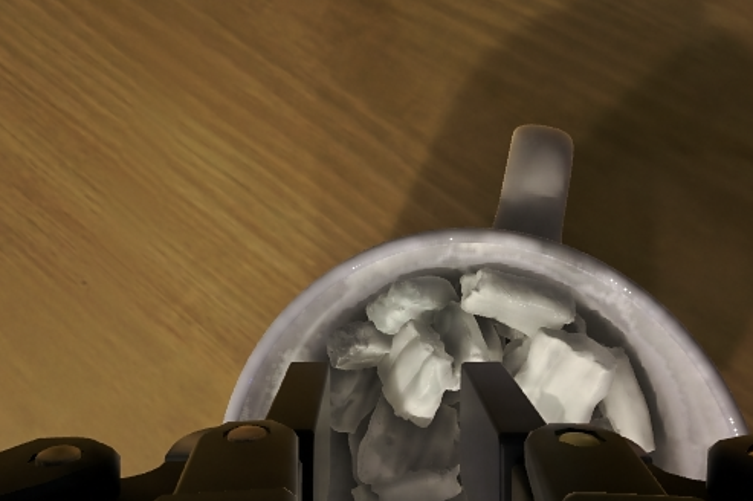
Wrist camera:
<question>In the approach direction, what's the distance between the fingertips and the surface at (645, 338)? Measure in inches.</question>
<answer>2.0</answer>
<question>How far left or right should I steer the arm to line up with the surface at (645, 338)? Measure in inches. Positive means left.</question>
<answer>-2.6</answer>
